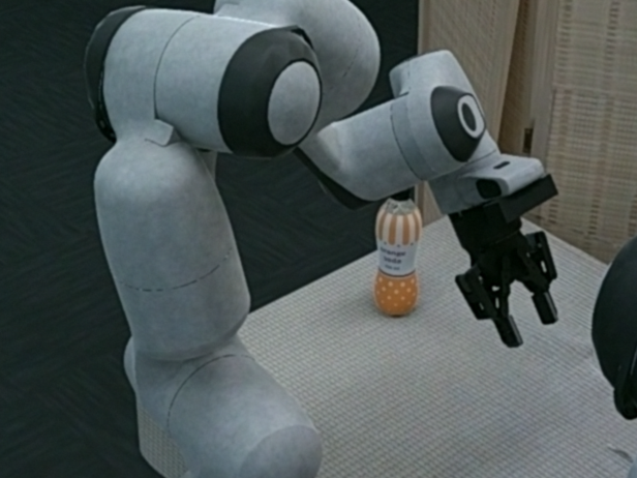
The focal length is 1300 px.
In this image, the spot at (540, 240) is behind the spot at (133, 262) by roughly 48 cm.
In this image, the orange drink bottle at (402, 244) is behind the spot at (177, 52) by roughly 83 cm.
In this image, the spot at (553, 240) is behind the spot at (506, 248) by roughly 62 cm.
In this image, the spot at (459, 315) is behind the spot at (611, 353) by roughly 116 cm.
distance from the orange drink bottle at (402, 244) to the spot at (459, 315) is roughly 16 cm
